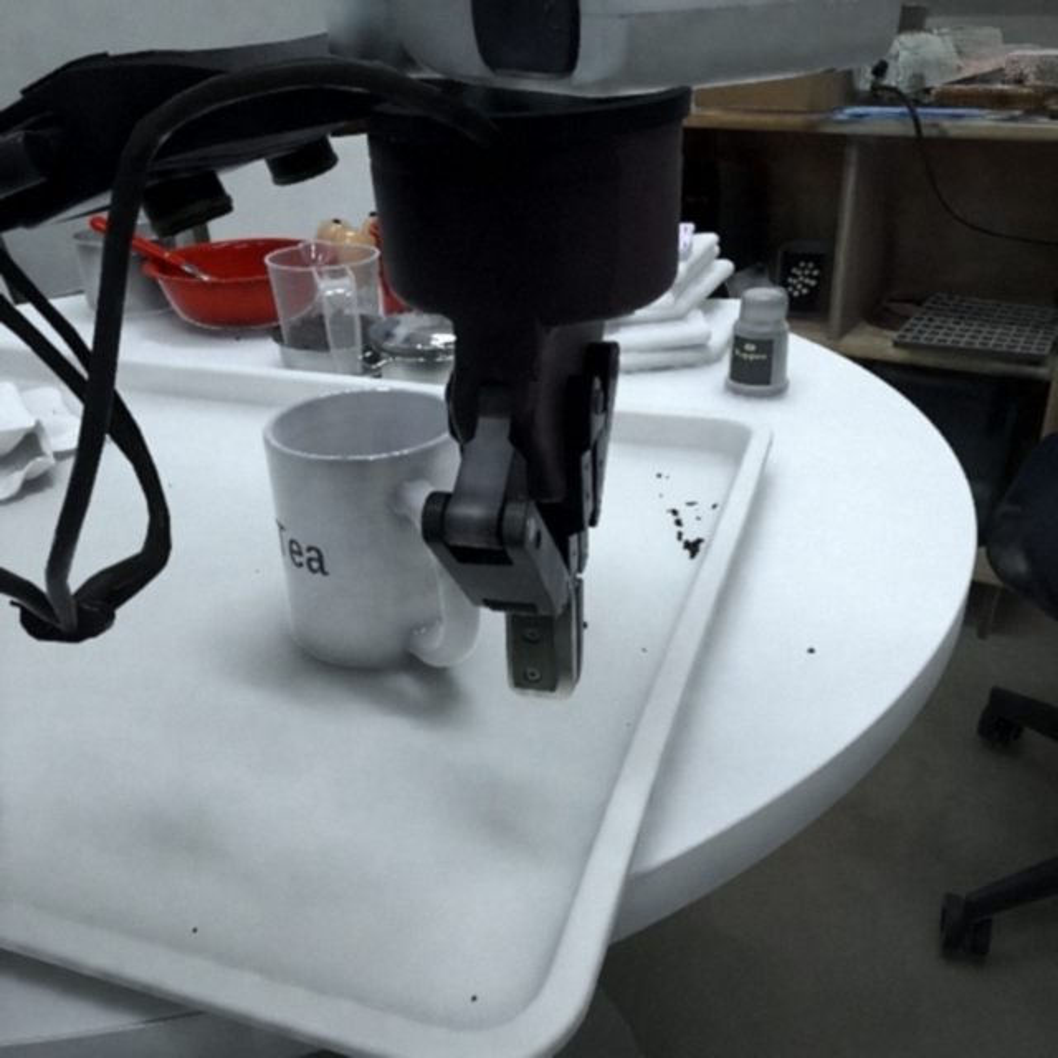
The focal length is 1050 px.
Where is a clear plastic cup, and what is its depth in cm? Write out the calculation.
Pixel: (303, 280)
Edges: (276, 306), (378, 308)
Size in pixels = sqrt((378 - 276)^2 + (308 - 306)^2) = 102 px
Physical size: about 7.4 cm
Distance = focal length * physical size / size in pixels = 1050 * 7.4 / 102 = 76.2 cm
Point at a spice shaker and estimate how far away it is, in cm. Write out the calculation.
Pixel: (744, 374)
Edges: (756, 398), (759, 324)
Size in pixels = sqrt((759 - 756)^2 + (398 - 324)^2) = 74 px
Physical size: about 5.0 cm
Distance = focal length * physical size / size in pixels = 1050 * 5.0 / 74 = 70.9 cm
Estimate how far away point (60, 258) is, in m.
1.636
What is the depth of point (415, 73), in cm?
21.0
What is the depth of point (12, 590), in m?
0.253
